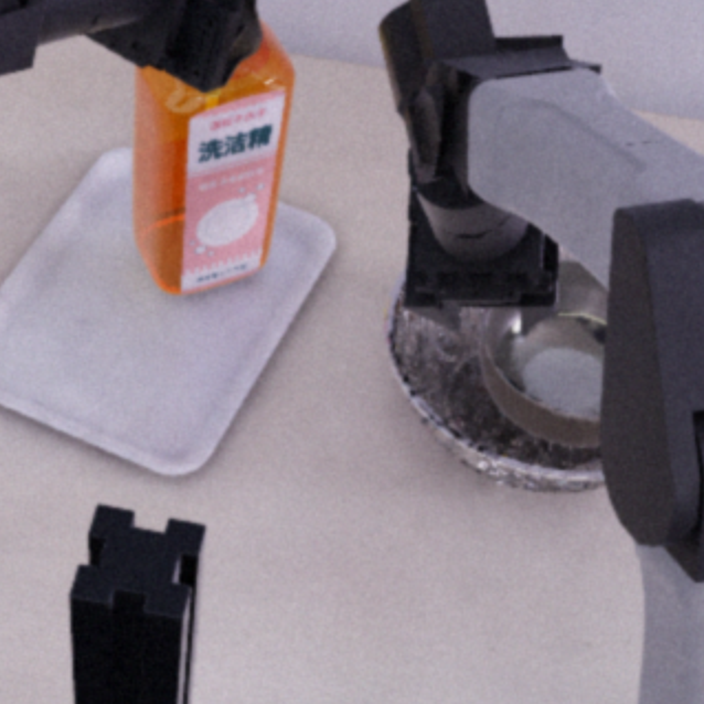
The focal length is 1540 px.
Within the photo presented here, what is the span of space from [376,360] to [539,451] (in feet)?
0.430

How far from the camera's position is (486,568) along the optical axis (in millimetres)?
980

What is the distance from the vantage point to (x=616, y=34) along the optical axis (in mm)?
1212

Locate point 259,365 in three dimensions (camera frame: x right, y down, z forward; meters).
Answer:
(-0.063, 0.009, 1.044)

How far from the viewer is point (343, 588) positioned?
3.145ft

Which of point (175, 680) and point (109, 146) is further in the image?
point (109, 146)

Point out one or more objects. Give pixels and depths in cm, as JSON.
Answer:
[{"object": "large silver container", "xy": [446, 435], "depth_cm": 94.3}, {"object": "white tray", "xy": [186, 385], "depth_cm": 103.9}]

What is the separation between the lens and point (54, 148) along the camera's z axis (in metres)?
1.168

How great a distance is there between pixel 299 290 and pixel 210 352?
3.17 inches

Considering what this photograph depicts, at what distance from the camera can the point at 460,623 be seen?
37.51 inches

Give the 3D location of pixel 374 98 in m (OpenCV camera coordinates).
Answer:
(0.017, -0.201, 1.240)

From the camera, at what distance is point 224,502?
98.8 cm

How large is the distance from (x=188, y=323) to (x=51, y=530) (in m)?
0.191

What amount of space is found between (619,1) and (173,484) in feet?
1.669

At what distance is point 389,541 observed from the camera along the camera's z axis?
38.73 inches

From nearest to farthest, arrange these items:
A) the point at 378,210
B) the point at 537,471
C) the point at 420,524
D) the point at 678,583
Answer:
the point at 678,583, the point at 537,471, the point at 420,524, the point at 378,210

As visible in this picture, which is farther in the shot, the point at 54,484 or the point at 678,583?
the point at 54,484

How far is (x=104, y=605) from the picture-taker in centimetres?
38.5
